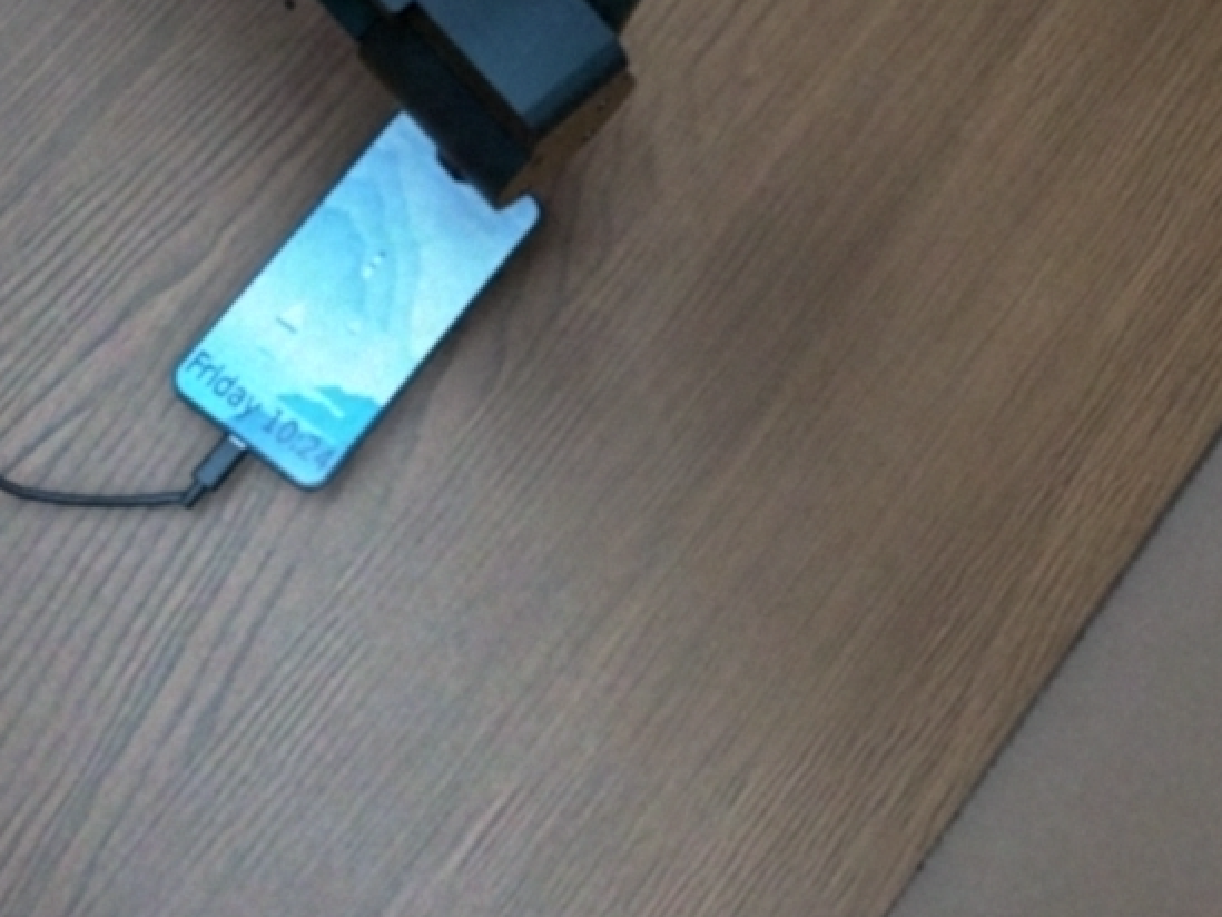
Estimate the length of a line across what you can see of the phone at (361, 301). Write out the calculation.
Actual size ≈ 7.7 cm
Edge pixels: (285, 238), (431, 359)
Size in pixels = √((431 - 285)² + (359 - 238)²) = 190 px
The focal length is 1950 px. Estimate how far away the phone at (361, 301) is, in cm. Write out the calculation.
Distance from the camera = focal length × actual size / size in pixels = 1950 × 7.7 / 190 = 79.0 cm
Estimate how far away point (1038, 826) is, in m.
0.718
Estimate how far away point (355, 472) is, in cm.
79.6
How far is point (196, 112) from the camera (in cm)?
80.5
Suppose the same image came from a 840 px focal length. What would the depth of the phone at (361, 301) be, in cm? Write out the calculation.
Distance from the camera = focal length × actual size / size in pixels = 840 × 7.7 / 190 = 34.0 cm
